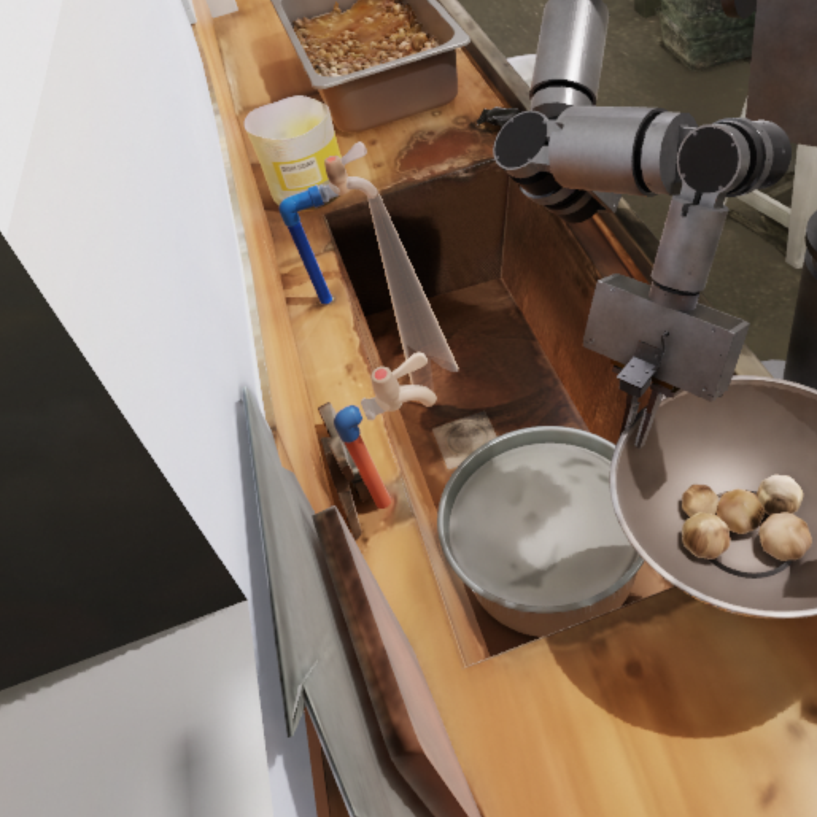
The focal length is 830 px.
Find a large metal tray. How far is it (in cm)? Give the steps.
Position in the image: (412, 77)
Edges: (303, 67), (454, 20)
Size in the image = √((454 - 303)² + (67 - 20)²) = 158 px
True size ≈ 32.6 cm
Distance from the camera = focal length · true size / size in the image = 830 · 32.6 / 158 = 171.3 cm
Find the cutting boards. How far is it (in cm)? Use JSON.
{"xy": [388, 692], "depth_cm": 59.2}
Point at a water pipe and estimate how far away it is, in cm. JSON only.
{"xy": [353, 417], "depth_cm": 92.9}
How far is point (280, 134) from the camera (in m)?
1.588
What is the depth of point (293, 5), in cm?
197.6
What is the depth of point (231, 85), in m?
1.987
